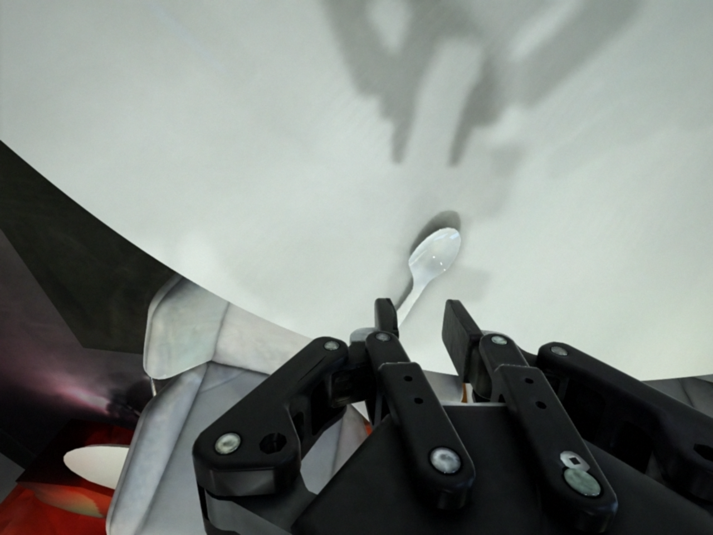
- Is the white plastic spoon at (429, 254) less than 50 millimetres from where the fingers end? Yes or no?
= no
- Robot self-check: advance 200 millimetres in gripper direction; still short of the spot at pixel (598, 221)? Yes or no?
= no
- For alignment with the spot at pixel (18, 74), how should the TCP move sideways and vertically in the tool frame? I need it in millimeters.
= left: 215 and up: 117
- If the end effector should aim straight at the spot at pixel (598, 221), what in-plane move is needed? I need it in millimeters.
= right: 135 and up: 32
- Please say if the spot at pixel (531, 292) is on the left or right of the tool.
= right
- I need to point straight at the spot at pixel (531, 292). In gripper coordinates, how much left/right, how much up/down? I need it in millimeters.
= right: 114 and down: 32
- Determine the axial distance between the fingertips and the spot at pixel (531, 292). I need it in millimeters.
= 106
